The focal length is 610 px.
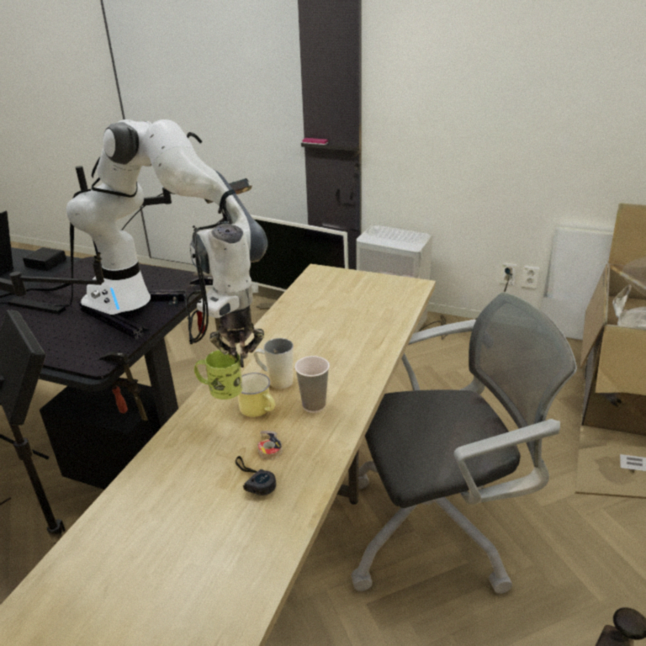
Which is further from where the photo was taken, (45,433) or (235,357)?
(45,433)

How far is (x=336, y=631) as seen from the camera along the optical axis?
1.850 metres

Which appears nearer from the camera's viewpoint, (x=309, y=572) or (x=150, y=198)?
(x=309, y=572)

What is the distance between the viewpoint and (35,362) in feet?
3.778

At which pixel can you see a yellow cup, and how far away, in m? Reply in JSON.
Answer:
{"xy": [255, 396], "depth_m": 1.631}

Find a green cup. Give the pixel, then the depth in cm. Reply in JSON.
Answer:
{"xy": [230, 386], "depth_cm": 150.7}

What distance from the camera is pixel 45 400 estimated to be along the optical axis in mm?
2876

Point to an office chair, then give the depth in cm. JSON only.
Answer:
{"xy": [511, 357], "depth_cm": 188.0}

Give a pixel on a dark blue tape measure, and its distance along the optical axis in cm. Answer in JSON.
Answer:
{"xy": [263, 487], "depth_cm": 140.2}

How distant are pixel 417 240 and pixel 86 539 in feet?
7.181

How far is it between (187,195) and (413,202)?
1.911 metres

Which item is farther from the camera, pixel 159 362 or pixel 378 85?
pixel 378 85

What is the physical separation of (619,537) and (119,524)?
1.672 meters

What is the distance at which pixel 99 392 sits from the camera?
224.6 centimetres

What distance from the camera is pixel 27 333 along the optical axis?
1.214 m

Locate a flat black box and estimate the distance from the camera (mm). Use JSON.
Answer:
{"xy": [52, 256], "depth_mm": 2356}

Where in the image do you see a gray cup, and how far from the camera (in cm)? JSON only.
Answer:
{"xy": [318, 367], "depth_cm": 168.1}

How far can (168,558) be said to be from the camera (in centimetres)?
128.5

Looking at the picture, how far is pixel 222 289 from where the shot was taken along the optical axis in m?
1.372

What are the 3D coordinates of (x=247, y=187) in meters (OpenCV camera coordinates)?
(-0.252, -0.451, 2.055)

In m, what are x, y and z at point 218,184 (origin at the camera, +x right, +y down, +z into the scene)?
(-0.253, -0.334, 1.486)

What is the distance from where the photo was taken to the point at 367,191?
328.5cm

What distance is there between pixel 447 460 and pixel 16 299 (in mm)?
1527
